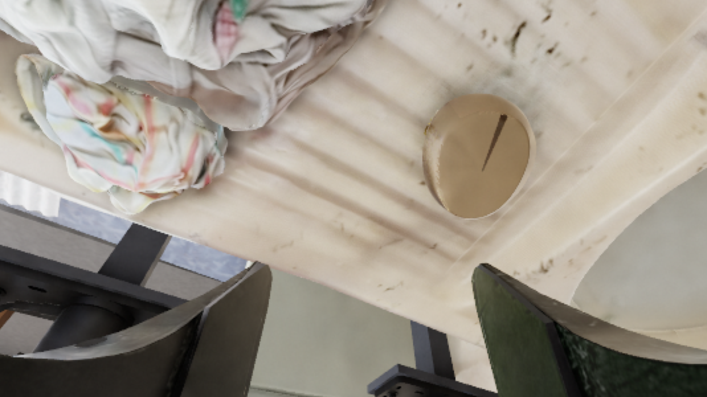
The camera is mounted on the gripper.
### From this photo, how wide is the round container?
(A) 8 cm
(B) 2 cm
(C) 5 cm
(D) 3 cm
(A)

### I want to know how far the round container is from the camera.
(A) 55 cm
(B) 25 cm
(B)

